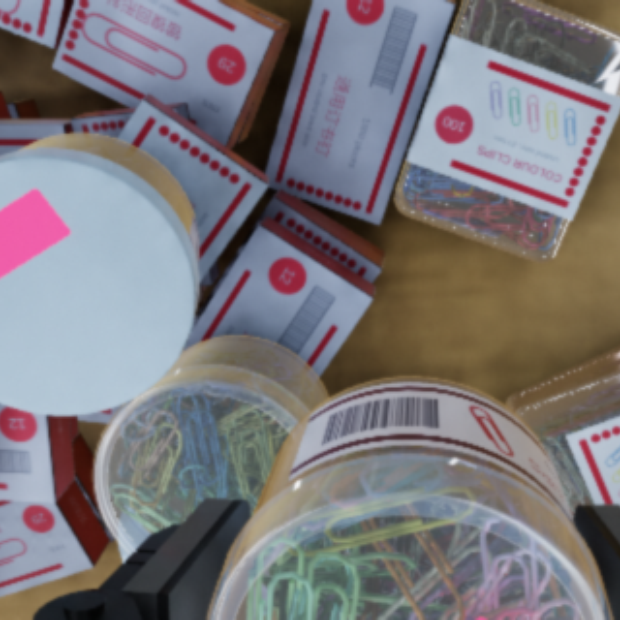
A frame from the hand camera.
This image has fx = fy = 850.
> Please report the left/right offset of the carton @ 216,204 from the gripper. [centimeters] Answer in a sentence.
Lining my fingers up with the carton @ 216,204 takes a sideways move of 5 centimeters left.
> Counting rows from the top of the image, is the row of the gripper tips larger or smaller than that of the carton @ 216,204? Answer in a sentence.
The row number is larger for the gripper tips.
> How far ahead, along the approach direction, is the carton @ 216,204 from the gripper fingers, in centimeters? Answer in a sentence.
Along the gripper's pointing direction, the carton @ 216,204 lies ahead of the fingertips by 9 centimeters.
